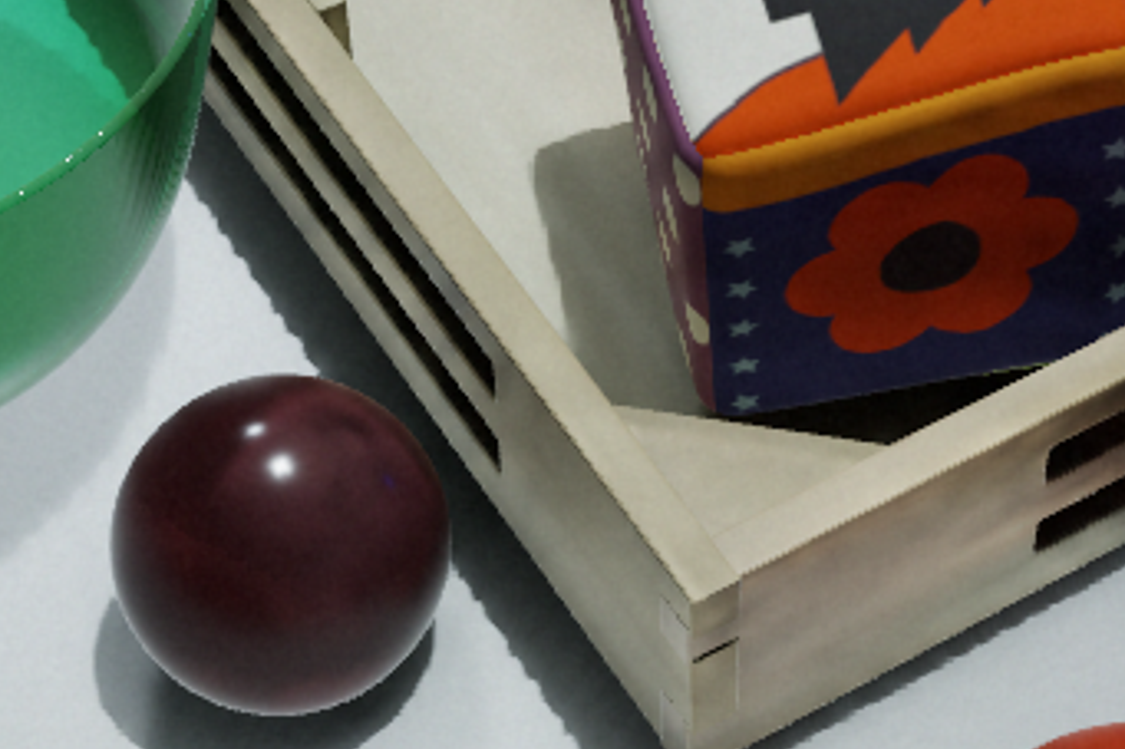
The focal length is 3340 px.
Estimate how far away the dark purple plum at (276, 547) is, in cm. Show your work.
Physical size ≈ 5.4 cm
Opposite edges: (158, 666), (402, 422)
Apparent size = √((402 - 158)² + (666 - 422)²) = 345 px
Distance = focal length × physical size / apparent size = 3340 × 5.4 / 345 = 52.3 cm
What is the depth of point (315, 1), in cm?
57.3
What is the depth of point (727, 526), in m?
0.514
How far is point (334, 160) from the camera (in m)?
0.577
